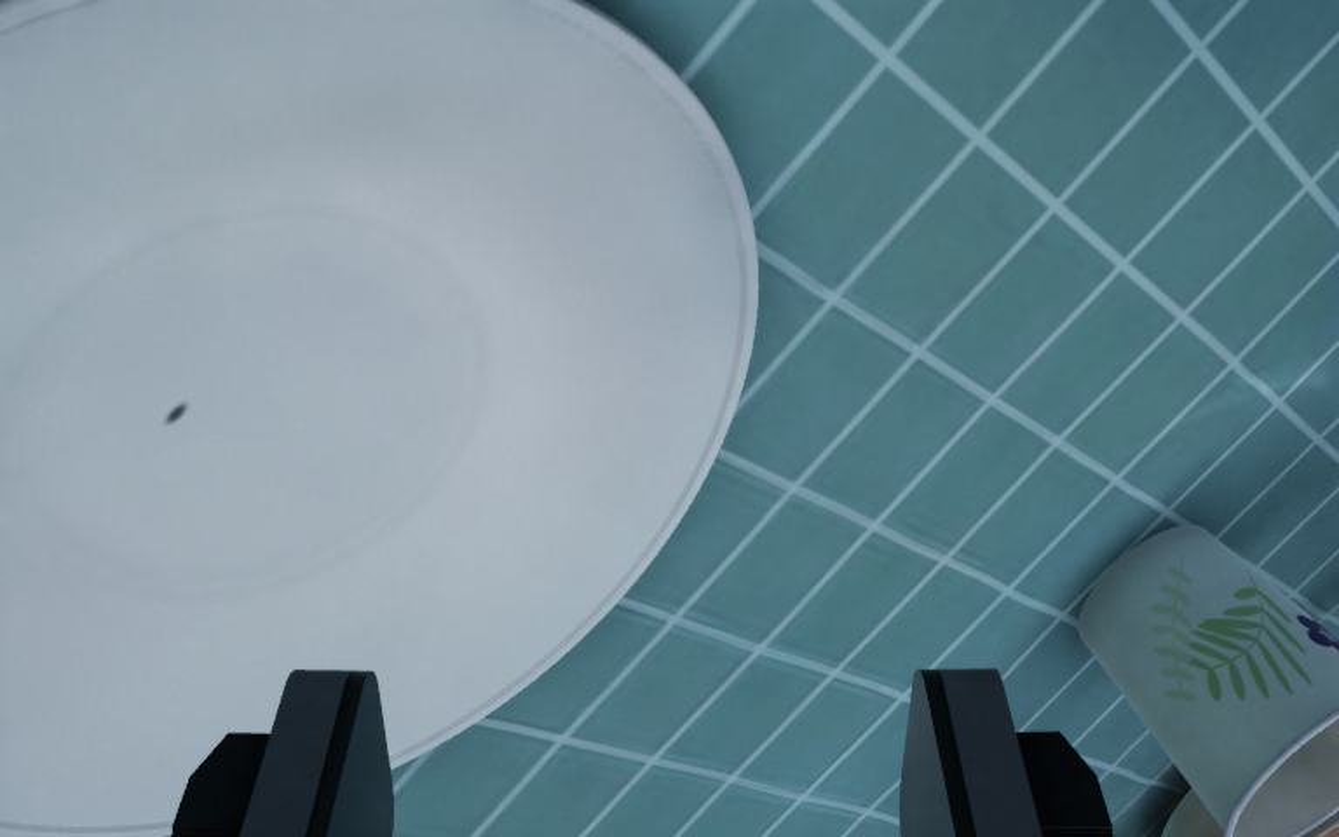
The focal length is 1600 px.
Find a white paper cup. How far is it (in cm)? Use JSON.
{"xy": [1205, 663], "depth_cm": 48.0}
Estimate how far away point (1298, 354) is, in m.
0.482
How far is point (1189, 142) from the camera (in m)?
0.392
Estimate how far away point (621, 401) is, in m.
0.341
